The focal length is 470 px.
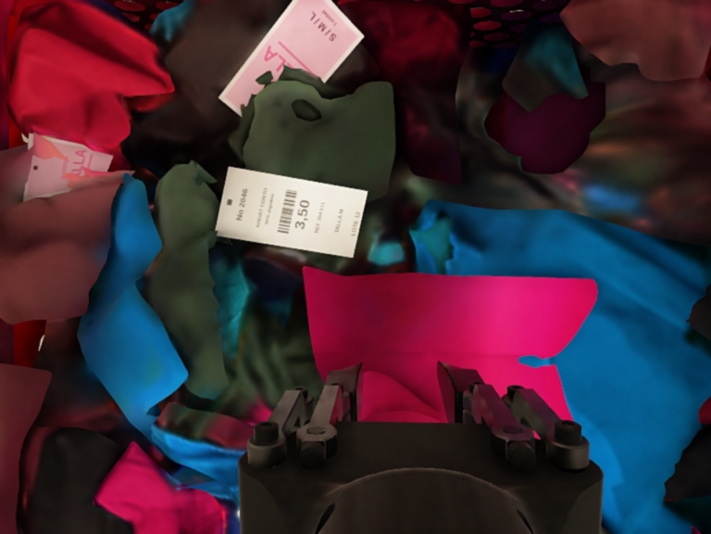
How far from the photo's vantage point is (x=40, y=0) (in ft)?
1.010

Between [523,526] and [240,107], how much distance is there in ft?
0.999

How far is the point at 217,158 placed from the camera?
0.316m

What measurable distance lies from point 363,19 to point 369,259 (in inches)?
6.26

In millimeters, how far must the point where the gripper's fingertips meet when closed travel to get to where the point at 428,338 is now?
34

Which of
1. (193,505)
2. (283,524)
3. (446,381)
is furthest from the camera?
(193,505)

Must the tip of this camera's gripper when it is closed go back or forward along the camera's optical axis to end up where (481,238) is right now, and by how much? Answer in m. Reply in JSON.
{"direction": "forward", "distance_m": 0.063}

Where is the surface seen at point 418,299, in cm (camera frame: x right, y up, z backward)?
(3.5, -1.8, -26.5)

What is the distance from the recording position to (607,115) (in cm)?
33.0

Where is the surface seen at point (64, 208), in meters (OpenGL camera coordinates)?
(-0.182, 0.037, -0.296)

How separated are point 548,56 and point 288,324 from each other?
25.2 cm

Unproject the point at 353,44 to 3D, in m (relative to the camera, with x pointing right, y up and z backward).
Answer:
(-0.002, 0.144, -0.307)

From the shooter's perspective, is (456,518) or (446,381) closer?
(456,518)

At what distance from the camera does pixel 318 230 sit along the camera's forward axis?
297mm

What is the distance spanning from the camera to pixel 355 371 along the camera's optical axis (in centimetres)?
20.3

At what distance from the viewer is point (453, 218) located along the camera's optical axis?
0.312 metres

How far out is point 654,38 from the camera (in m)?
0.268

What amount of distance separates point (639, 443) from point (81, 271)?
33.7 centimetres

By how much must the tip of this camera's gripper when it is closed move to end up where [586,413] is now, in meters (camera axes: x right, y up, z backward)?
(0.102, -0.028, -0.017)

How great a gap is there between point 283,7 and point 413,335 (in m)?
0.221

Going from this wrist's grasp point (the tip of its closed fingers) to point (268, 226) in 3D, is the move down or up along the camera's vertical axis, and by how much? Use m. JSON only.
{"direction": "up", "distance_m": 0.077}

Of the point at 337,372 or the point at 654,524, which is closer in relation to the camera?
the point at 337,372

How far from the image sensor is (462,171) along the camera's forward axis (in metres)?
0.337

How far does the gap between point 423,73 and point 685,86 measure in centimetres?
15.8

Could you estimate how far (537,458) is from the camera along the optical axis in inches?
4.88

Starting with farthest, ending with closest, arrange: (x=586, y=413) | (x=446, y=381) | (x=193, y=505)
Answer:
(x=193, y=505)
(x=586, y=413)
(x=446, y=381)

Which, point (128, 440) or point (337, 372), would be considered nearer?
point (337, 372)
